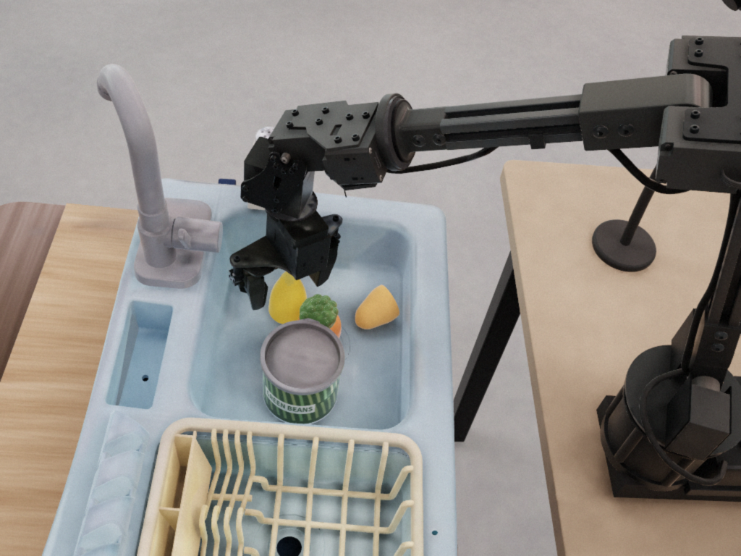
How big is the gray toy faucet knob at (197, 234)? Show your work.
Actual size: about 3.9 cm
Edges: (172, 231), (222, 237)
Size in the image = sqrt((222 - 172)^2 + (237 - 231)^2) = 50 px
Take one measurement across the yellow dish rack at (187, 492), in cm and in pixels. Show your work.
Actual size: about 18.4 cm
Edges: (151, 486), (422, 486)
Size in the image = 422 - 151 = 271 px
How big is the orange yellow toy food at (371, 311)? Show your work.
Actual size: about 3.9 cm
Edges: (356, 322), (393, 297)
Size in the image = sqrt((393 - 356)^2 + (322 - 297)^2) = 45 px
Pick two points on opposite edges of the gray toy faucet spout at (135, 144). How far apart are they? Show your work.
Actual size: about 12.6 cm
Edges: (110, 64), (163, 230)
Size in the image = sqrt((163 - 110)^2 + (230 - 64)^2) = 174 px
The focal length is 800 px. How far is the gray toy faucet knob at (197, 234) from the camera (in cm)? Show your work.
Depth = focal length * actual size / size in the image = 800 * 3.9 / 50 = 62.4 cm
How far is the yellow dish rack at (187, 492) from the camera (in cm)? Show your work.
Depth = focal length * actual size / size in the image = 800 * 18.4 / 271 = 54.3 cm
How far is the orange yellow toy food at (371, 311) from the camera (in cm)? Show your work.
Depth = focal length * actual size / size in the image = 800 * 3.9 / 45 = 69.3 cm
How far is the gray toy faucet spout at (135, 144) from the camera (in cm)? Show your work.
Depth = focal length * actual size / size in the image = 800 * 12.6 / 174 = 57.9 cm
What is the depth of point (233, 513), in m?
0.591
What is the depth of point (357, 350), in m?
0.690
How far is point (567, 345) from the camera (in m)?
0.810
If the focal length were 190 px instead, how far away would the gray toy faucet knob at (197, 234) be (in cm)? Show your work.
Depth = focal length * actual size / size in the image = 190 * 3.9 / 50 = 14.8 cm
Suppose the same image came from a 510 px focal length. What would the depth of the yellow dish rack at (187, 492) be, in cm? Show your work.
Depth = focal length * actual size / size in the image = 510 * 18.4 / 271 = 34.6 cm
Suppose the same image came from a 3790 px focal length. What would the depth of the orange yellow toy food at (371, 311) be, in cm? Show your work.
Depth = focal length * actual size / size in the image = 3790 * 3.9 / 45 = 328.5 cm
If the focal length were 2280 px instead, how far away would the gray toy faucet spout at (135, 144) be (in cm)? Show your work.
Depth = focal length * actual size / size in the image = 2280 * 12.6 / 174 = 165.1 cm
